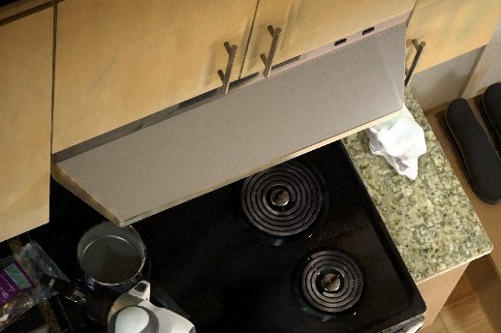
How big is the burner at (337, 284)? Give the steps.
True span ≈ 18.1 cm
Endpoints: (290, 284), (370, 284)
Apparent span = 370 - 290 = 80 px
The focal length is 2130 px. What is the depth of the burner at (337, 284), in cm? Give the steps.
Distance = focal length × true span / apparent span = 2130 × 18.1 / 80 = 481.9 cm
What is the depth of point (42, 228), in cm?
480.7
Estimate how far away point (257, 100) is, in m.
4.068
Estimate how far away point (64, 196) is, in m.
4.809
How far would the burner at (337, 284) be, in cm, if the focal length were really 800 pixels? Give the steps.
Distance = focal length × true span / apparent span = 800 × 18.1 / 80 = 181.0 cm
